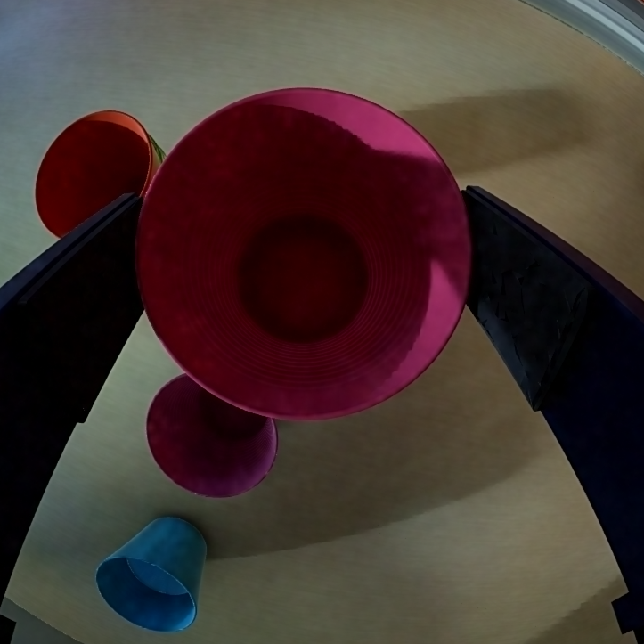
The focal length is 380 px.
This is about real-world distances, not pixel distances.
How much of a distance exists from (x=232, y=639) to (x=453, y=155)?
20.28 inches

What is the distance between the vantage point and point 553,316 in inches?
2.10

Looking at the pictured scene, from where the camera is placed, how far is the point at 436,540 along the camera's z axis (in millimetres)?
294

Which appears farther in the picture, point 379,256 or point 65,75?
point 65,75

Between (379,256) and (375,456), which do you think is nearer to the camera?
(379,256)

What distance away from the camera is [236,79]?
27.9 centimetres

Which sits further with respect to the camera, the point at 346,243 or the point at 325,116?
the point at 346,243

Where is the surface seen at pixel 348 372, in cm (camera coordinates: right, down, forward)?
(0.7, 1.4, 10.1)

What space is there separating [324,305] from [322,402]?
8.1 centimetres

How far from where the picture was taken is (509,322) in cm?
6.8

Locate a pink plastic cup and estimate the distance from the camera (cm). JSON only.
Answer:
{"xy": [344, 250], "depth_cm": 16.1}

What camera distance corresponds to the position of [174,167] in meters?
0.079

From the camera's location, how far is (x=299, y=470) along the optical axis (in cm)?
28.7

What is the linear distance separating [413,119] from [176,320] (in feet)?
0.953

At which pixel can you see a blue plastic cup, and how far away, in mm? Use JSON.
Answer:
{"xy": [156, 591], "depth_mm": 237}

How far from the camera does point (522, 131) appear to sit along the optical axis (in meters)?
0.293

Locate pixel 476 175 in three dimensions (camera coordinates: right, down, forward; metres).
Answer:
(0.136, -0.124, 0.291)

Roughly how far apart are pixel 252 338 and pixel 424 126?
262mm

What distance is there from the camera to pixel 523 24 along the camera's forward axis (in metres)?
0.293
